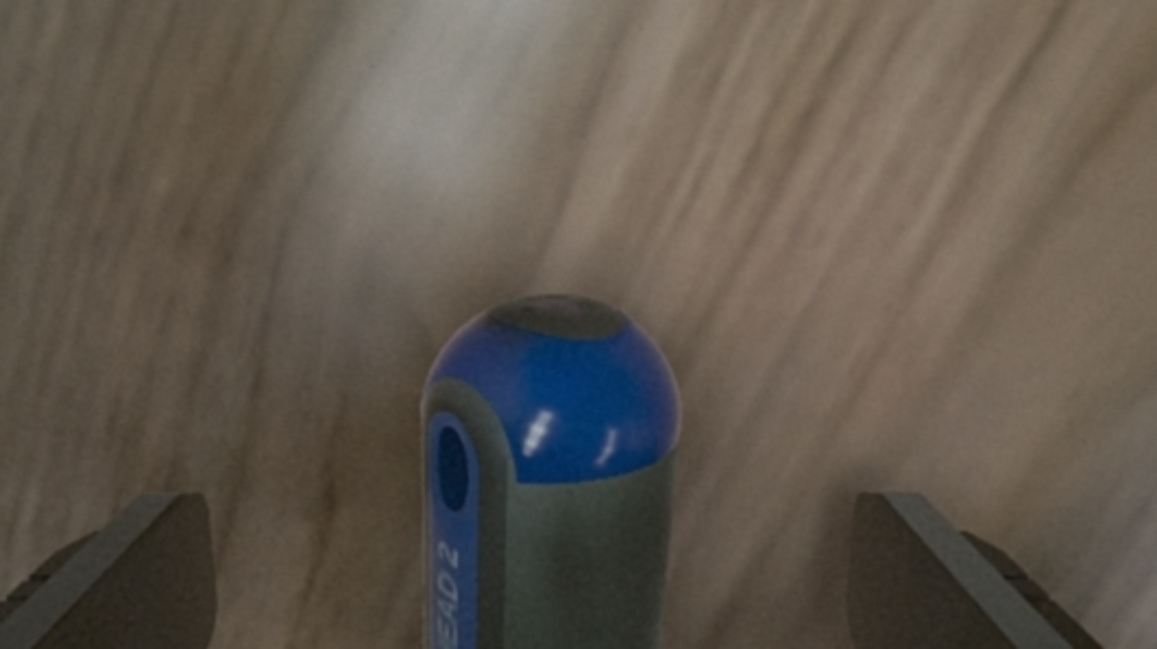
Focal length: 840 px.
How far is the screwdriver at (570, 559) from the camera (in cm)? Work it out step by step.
Actual size ≈ 3.1 cm
Edge pixels: (423, 559), (668, 559)
Size in the image = 668 - 423 = 245 px
Distance = focal length * actual size / size in the image = 840 * 3.1 / 245 = 10.6 cm
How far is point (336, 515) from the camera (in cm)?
13.6
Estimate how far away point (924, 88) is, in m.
0.12
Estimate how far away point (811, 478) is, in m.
0.13
